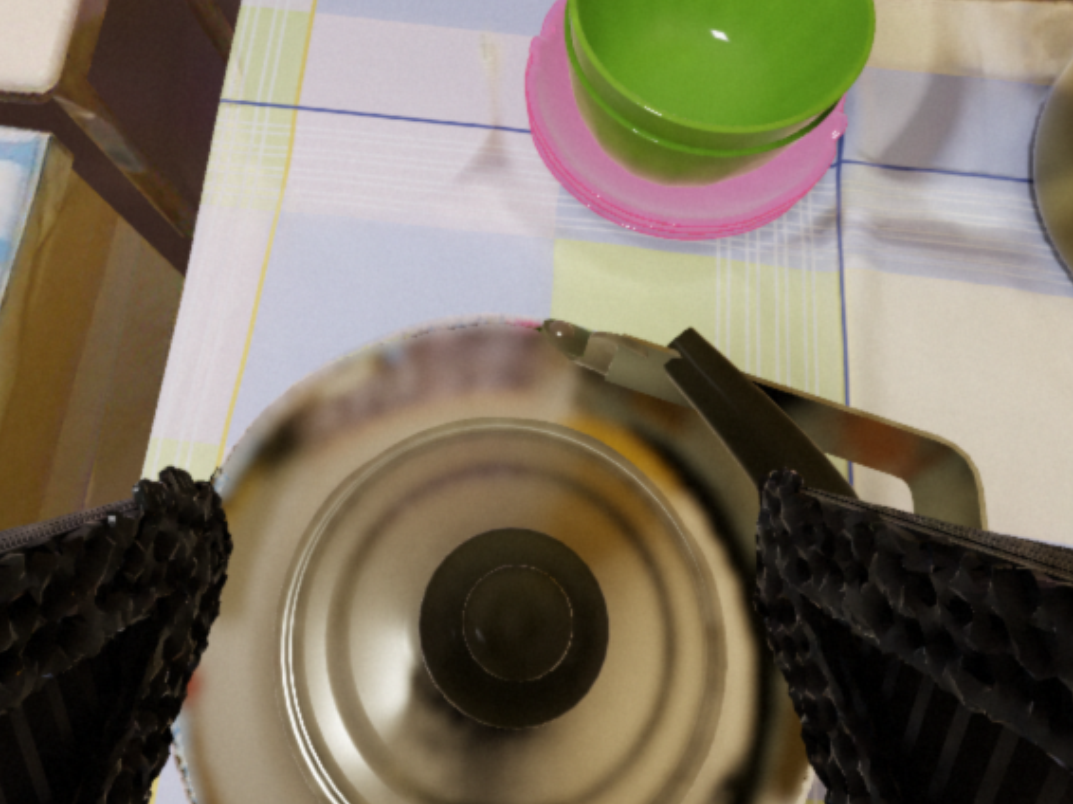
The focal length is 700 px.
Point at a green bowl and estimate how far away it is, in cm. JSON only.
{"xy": [751, 35], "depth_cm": 40.6}
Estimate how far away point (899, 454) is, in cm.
19.1
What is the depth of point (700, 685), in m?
0.177
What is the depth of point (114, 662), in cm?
8.0
